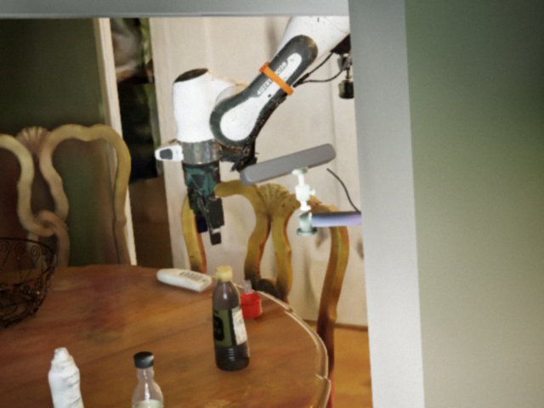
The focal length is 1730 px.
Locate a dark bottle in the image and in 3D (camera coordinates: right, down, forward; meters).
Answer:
[229,304], at (-0.082, 0.197, 3.375)

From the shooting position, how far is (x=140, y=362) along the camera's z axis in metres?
3.045

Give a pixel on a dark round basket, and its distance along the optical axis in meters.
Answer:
(4, 323), 3.680 meters

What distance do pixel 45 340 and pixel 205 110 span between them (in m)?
0.635

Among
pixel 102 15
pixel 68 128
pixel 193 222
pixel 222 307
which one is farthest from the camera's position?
pixel 68 128

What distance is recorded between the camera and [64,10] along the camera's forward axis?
1.932 meters

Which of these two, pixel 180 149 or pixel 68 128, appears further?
pixel 68 128

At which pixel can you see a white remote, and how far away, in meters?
(195, 283), 3.796 meters

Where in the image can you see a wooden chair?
(25, 144)

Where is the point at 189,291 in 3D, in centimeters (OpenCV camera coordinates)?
(-18.2, 19.4, 380.3)

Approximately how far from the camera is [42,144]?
4425 mm

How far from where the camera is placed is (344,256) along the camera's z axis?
376.0 centimetres

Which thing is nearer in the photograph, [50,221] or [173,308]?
[173,308]

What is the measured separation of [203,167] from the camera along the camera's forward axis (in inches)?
134.45

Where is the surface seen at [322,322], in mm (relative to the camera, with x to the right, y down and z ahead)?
(112, 262, 3819)

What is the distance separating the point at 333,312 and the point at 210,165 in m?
0.572

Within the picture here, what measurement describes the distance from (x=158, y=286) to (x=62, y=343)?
1.046 feet

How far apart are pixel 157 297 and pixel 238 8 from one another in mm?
1967

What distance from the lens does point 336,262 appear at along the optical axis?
12.333ft

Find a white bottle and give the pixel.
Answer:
(69, 380)

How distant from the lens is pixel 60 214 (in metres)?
4.457

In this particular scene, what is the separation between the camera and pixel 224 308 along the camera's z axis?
11.076 feet
